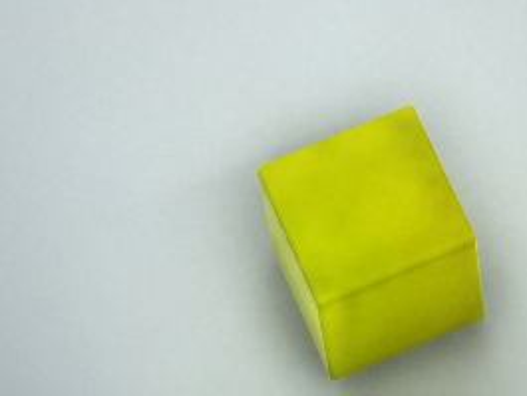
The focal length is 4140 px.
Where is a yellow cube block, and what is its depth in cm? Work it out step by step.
Position in the image: (402, 263)
Endpoints: (330, 137), (417, 345)
Size in the image = √((417 - 330)² + (345 - 137)²) = 225 px
Actual size ≈ 4.0 cm
Distance from the camera = focal length × actual size / size in the image = 4140 × 4.0 / 225 = 73.6 cm
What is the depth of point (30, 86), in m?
0.756
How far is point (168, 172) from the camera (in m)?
0.745
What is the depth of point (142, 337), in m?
0.727
